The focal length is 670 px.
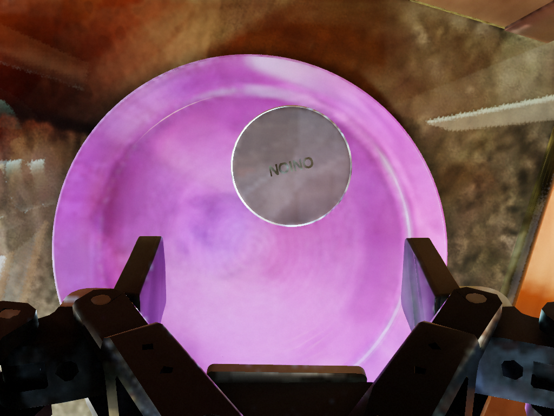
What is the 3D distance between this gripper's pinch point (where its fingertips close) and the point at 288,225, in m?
0.039

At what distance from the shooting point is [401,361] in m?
0.118

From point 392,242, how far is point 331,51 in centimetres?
9.9

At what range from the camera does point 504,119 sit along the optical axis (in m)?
0.330

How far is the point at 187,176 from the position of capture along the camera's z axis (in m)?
0.330

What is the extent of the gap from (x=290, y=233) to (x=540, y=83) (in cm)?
14.3

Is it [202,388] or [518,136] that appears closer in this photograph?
[202,388]

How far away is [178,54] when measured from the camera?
0.328 metres

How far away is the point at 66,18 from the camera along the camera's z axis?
0.327 metres

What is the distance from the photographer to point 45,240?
0.336 metres

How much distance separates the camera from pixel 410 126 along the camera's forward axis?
0.330 m

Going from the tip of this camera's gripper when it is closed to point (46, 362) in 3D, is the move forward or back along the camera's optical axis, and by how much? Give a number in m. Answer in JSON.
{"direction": "back", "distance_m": 0.059}

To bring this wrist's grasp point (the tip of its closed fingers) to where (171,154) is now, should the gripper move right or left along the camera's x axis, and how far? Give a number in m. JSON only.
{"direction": "left", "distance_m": 0.055}

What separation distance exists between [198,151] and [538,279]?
1087mm

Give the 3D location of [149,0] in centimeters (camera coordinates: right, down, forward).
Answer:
(-6.2, -10.1, 32.6)

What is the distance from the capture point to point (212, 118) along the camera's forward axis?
32.7 cm

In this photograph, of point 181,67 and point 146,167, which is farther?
point 146,167

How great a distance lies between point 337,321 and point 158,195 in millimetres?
110

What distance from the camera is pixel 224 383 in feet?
0.409

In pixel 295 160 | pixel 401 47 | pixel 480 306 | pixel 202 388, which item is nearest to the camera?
pixel 202 388

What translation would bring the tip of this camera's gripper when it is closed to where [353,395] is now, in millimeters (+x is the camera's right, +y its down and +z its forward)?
(11, 19, -81)

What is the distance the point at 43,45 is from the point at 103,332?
0.233 meters

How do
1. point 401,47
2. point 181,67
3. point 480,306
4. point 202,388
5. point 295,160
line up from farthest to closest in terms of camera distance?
point 401,47 > point 181,67 > point 295,160 > point 480,306 > point 202,388

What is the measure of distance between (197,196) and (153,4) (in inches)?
3.79

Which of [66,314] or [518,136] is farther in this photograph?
[518,136]

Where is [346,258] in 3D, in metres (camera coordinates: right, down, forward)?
(0.035, 0.025, 0.333)

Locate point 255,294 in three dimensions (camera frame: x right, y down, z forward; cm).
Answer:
(-1.1, 4.3, 33.5)
